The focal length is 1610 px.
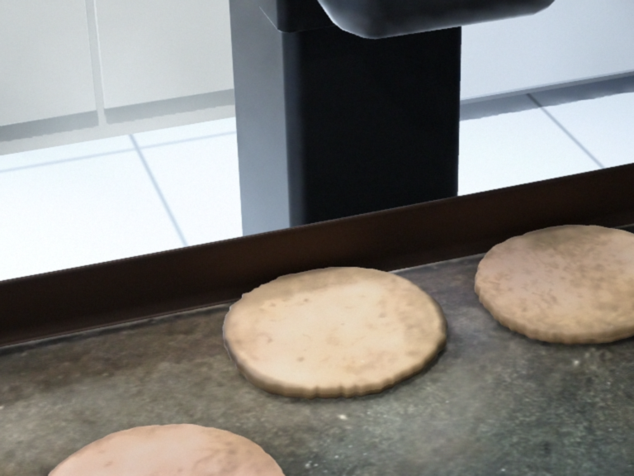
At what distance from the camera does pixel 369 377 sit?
2.703 feet

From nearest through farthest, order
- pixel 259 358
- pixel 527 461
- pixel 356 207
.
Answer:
1. pixel 527 461
2. pixel 259 358
3. pixel 356 207

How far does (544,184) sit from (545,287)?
0.077 metres

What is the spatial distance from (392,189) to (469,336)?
18.30 inches

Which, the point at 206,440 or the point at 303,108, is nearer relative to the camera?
the point at 206,440

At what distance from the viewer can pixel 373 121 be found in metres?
1.286

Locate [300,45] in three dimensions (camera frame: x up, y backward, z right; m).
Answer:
(0.147, -1.233, -0.013)

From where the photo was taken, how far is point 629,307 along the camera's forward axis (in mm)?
874

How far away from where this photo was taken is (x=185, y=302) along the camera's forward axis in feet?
2.950

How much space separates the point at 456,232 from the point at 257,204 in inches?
19.75

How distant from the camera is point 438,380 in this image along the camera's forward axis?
836mm

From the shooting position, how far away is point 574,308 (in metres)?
0.874

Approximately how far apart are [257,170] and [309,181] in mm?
112

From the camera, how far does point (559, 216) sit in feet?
3.134

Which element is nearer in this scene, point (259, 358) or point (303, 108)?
point (259, 358)

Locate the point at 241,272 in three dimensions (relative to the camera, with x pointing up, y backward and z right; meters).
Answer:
(-0.019, -0.903, -0.042)

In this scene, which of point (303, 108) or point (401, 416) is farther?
point (303, 108)

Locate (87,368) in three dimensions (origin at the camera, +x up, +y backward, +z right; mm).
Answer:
(-69, -852, -122)

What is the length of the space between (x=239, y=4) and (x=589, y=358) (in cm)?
59.7

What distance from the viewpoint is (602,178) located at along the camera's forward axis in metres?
0.952

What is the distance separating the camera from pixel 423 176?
132.8 cm

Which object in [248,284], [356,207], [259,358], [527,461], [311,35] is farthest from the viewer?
[356,207]

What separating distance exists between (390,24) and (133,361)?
318 millimetres
